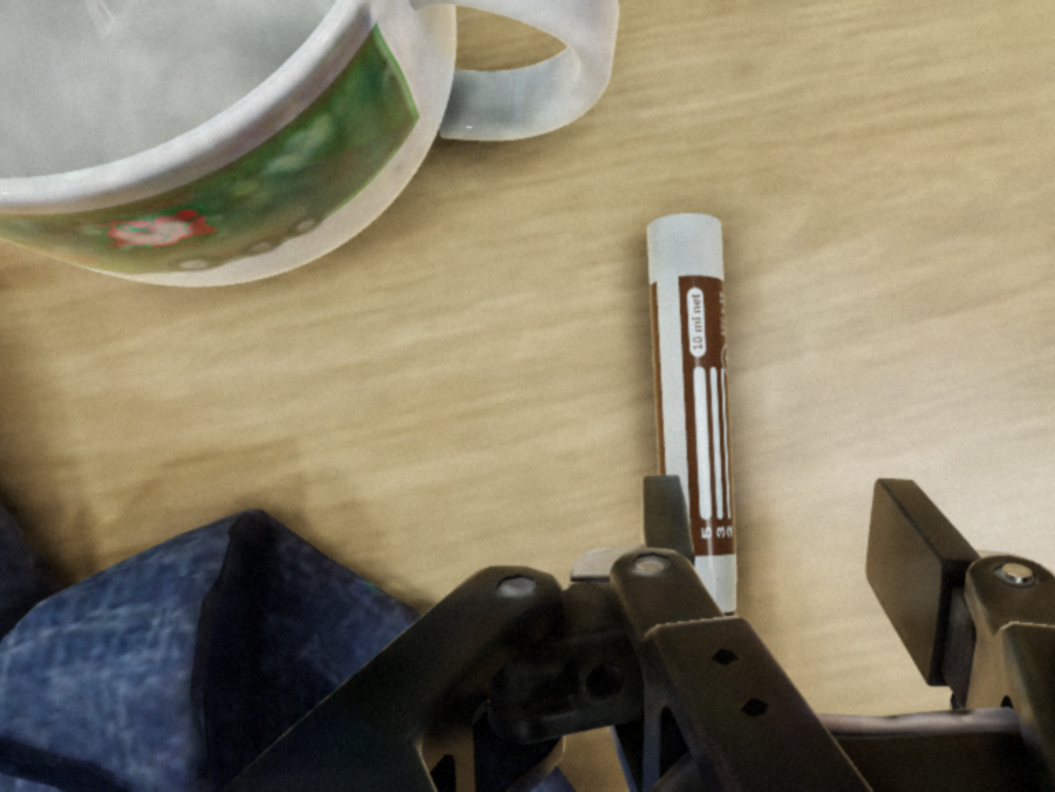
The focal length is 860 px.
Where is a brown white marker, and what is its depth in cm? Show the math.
Location: (699, 244)
Opposite edges: (655, 414), (729, 411)
Size in the image = sqrt((729 - 655)^2 + (414 - 411)^2) = 74 px
Real size ≈ 1.7 cm
Depth = focal length * real size / size in the image = 860 * 1.7 / 74 = 19.8 cm
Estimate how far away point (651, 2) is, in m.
0.228
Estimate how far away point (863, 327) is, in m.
0.216
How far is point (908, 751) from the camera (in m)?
0.089
